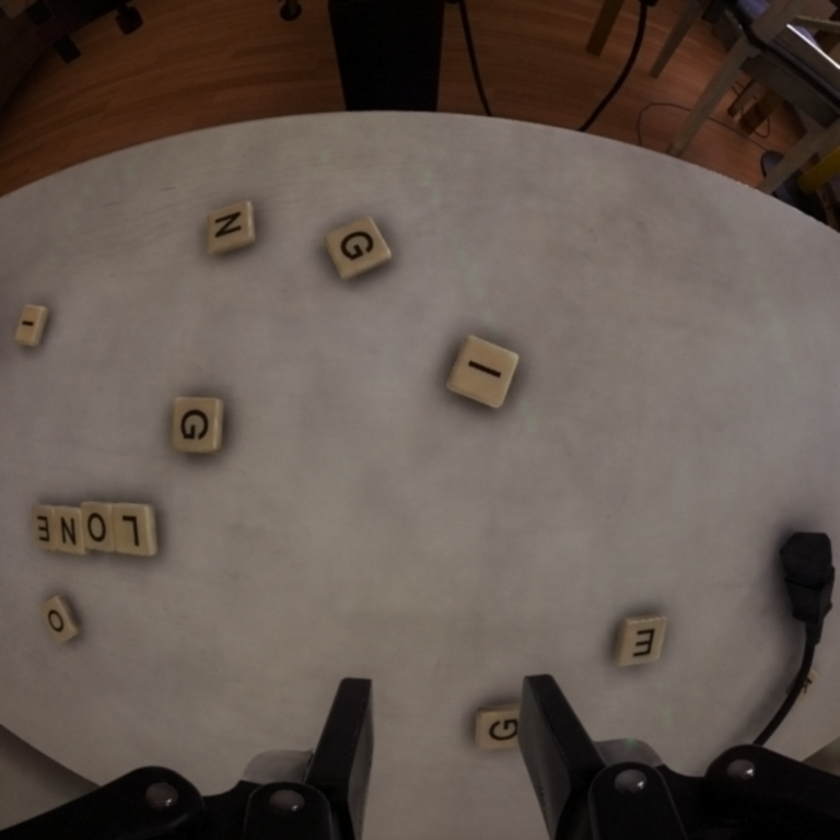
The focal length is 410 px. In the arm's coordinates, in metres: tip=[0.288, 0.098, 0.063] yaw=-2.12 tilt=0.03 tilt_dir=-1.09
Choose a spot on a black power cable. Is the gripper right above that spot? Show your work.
Black power cable: pixel (815, 567)
Where the gripper would land: (435, 635)
Offset right in the picture ~ 0.163 m
Offset up in the picture ~ 0.011 m
Picture right, in the arm's axes = (cos(yaw), sin(yaw)) = (cos(-2.12), sin(-2.12)) = (-0.522, -0.853)
Picture up, in the arm's axes = (-sin(yaw), cos(yaw)) = (0.853, -0.522)
Move = offset right * picture right + offset up * picture up = 0.163 * (-0.522, -0.853) + 0.011 * (0.853, -0.522) = (-0.076, -0.145) m
Target = tip + move = (0.288, 0.098) + (-0.076, -0.145) = (0.212, -0.047) m
Length of the move = sqrt((-0.076)**2 + (-0.145)**2) = 0.164 m
Lined up (within 0.02 m)? 0.164 >= 0.02, so no
